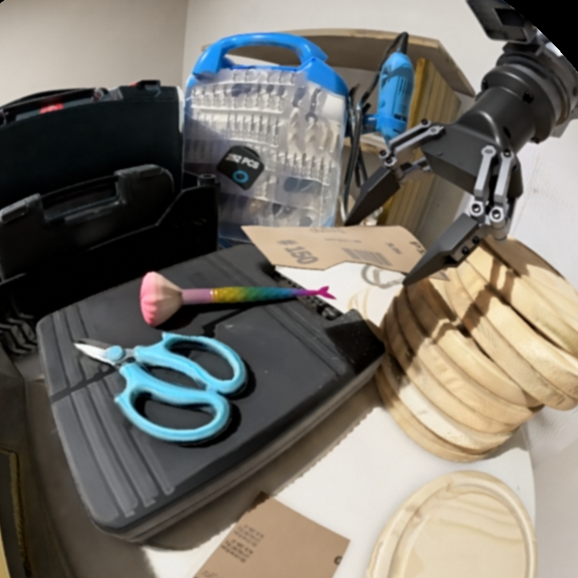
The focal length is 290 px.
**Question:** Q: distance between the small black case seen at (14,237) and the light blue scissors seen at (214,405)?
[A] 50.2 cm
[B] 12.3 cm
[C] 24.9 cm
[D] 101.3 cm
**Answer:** C

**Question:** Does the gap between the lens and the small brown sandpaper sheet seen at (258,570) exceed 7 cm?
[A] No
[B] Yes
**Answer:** B

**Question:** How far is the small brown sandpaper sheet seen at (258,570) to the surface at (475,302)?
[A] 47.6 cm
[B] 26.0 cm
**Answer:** B

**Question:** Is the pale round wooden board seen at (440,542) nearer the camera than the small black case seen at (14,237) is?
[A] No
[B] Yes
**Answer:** B

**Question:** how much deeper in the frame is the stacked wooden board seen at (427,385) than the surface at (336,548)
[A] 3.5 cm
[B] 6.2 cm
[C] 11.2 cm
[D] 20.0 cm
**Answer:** B

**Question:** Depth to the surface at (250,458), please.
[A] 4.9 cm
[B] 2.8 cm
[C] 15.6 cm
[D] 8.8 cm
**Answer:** C

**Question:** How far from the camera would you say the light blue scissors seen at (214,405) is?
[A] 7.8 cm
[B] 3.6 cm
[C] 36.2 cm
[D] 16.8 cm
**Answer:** D

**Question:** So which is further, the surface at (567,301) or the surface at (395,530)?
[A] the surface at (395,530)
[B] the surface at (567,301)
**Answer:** B

